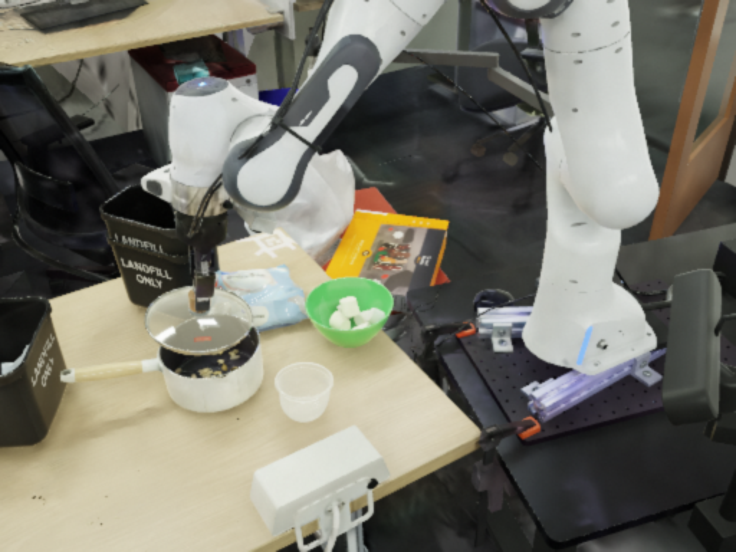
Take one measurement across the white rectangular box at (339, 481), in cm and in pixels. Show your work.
True size ≈ 18.4 cm
Endpoints: (263, 520), (383, 460)
Apparent size = sqrt((383 - 263)^2 + (520 - 460)^2) = 134 px
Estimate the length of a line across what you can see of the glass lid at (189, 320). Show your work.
True size ≈ 16.8 cm
Endpoints: (143, 320), (252, 320)
Apparent size = 252 - 143 = 109 px
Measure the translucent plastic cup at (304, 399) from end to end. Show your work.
True size ≈ 9.8 cm
Endpoints: (304, 362), (304, 422)
Apparent size = 422 - 362 = 60 px
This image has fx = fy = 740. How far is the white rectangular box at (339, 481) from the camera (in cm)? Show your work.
Distance = focal length * true size / apparent size = 740 * 18.4 / 134 = 101.6 cm
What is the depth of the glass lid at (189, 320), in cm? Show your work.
Distance = focal length * true size / apparent size = 740 * 16.8 / 109 = 114.1 cm
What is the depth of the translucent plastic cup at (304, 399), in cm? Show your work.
Distance = focal length * true size / apparent size = 740 * 9.8 / 60 = 120.9 cm
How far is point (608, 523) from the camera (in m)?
1.04
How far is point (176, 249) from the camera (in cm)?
126.8
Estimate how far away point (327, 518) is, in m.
1.03
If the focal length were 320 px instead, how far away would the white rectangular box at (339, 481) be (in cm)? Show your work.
Distance = focal length * true size / apparent size = 320 * 18.4 / 134 = 43.9 cm
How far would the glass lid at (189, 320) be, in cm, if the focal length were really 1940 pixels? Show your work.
Distance = focal length * true size / apparent size = 1940 * 16.8 / 109 = 299.0 cm
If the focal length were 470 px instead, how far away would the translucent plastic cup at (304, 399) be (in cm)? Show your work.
Distance = focal length * true size / apparent size = 470 * 9.8 / 60 = 76.8 cm
